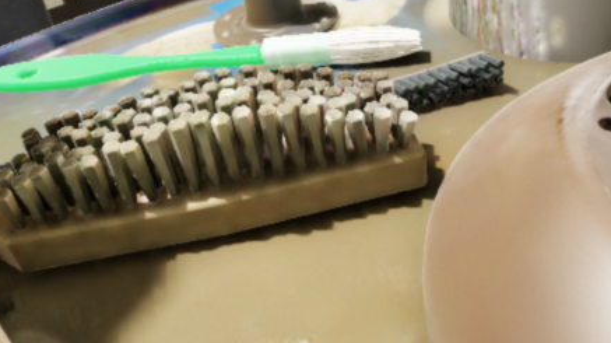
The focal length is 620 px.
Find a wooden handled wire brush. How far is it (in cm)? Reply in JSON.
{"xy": [140, 175], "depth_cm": 15.0}
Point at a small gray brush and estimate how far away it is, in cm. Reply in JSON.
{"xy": [455, 73], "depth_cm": 19.8}
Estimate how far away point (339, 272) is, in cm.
14.7
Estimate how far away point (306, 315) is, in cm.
13.7
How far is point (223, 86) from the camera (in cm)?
15.9
